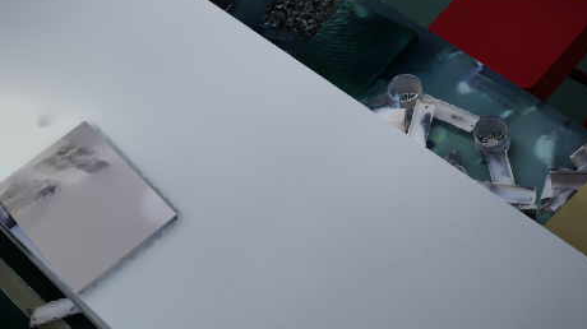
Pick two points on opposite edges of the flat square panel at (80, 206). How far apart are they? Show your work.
Physical size ≈ 14.8 cm
Endpoints: (35, 245), (129, 166)
Apparent size = √((129 - 35)² + (245 - 166)²) = 123 px
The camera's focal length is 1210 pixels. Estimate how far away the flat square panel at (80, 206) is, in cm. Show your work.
Depth = focal length · physical size / apparent size = 1210 · 14.8 / 123 = 145.6 cm
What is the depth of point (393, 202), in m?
1.402
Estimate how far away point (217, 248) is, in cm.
140.9
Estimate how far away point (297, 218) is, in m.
1.413
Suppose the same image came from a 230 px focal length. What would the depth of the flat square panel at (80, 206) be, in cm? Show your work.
Depth = focal length · physical size / apparent size = 230 · 14.8 / 123 = 27.7 cm
